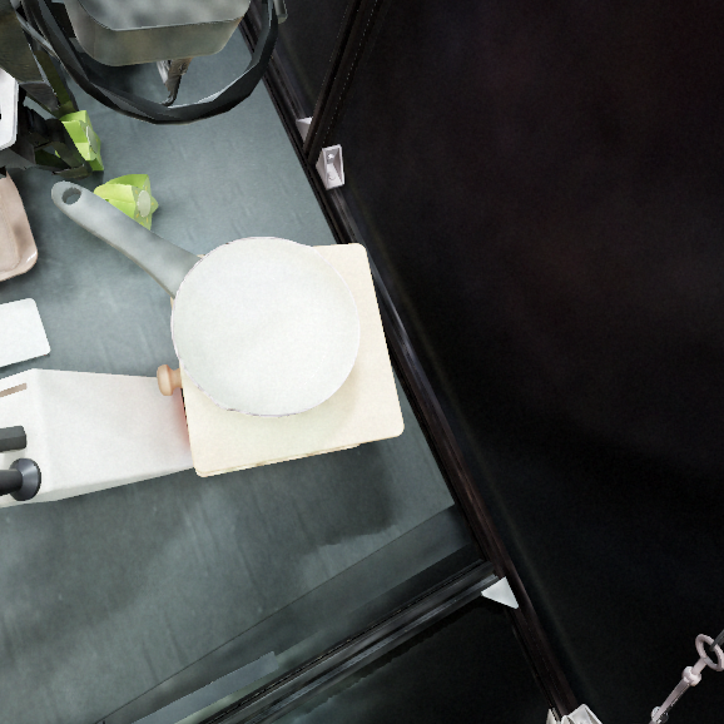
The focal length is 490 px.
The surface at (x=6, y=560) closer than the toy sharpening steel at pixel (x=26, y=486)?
no
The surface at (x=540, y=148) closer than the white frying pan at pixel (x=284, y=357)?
yes
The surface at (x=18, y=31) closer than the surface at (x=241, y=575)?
yes
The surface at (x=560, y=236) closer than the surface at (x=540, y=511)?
yes
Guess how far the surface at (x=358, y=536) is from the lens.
roughly 0.439 metres
